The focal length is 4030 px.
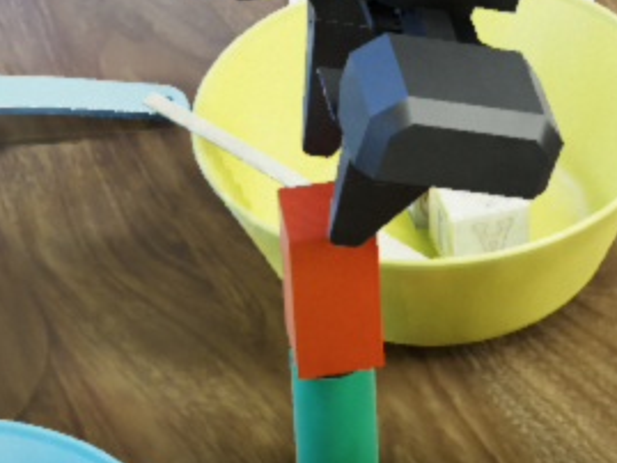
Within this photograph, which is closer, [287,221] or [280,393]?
[287,221]

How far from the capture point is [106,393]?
1.434m

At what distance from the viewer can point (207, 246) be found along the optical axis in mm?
1496

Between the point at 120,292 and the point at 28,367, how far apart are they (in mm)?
51

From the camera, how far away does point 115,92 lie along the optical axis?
155.3 centimetres

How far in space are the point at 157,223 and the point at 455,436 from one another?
0.168 metres

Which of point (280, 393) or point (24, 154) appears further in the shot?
point (24, 154)

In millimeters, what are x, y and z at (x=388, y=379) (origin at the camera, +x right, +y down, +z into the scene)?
(29, 53, 1430)

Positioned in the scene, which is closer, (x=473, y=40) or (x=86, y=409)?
(x=473, y=40)

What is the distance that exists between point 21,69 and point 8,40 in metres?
0.022

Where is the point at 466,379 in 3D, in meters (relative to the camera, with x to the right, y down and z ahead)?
(0.056, 0.052, 1.428)

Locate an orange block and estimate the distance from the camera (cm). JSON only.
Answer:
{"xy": [326, 322], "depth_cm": 132.7}

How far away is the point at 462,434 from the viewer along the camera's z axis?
140.5 centimetres

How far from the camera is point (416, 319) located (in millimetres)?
1414

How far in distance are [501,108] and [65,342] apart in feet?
1.022

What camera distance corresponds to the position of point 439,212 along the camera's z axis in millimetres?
1462

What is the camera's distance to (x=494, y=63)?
1.213 meters

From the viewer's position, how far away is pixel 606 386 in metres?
1.420
